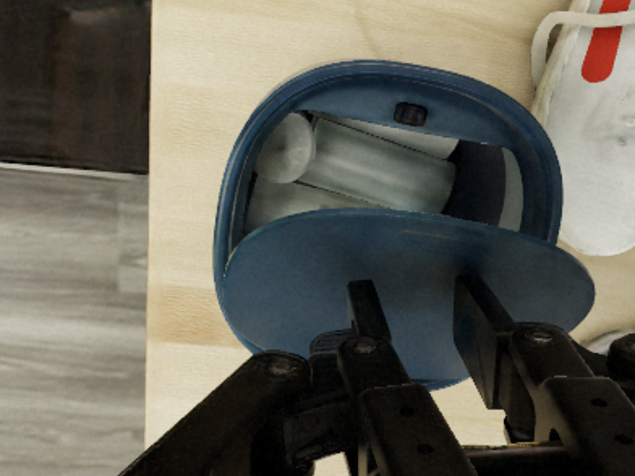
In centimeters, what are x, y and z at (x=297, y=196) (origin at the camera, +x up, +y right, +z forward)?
(2.2, -1.1, 30.2)

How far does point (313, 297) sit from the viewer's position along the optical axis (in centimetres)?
18.7

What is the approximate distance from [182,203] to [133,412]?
1.175 meters

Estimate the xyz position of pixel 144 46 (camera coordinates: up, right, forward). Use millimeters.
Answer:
(381, -343, 1135)

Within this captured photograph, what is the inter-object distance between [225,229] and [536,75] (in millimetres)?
223

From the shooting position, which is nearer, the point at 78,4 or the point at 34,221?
the point at 78,4

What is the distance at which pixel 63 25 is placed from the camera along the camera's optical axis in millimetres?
1118

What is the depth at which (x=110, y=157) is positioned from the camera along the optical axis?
1.198m

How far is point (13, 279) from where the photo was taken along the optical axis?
126.9 cm

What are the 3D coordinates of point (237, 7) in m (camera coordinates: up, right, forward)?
(0.130, -0.045, 0.324)

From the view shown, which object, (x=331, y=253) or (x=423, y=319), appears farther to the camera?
(x=423, y=319)

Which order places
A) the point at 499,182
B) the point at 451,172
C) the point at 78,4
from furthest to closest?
the point at 78,4
the point at 451,172
the point at 499,182

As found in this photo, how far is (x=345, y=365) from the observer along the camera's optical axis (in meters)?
0.114

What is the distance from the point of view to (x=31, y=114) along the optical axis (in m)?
1.165

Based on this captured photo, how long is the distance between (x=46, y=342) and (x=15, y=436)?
278mm

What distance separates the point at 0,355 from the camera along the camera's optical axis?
132.3cm

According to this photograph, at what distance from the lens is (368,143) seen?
0.302 metres

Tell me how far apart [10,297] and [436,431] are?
1.394 m

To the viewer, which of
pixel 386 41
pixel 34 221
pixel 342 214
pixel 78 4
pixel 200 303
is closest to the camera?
pixel 342 214

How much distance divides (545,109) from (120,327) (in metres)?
1.182

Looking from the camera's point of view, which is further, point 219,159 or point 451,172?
point 219,159

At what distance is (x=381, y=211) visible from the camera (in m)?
0.145

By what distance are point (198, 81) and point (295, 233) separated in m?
0.211
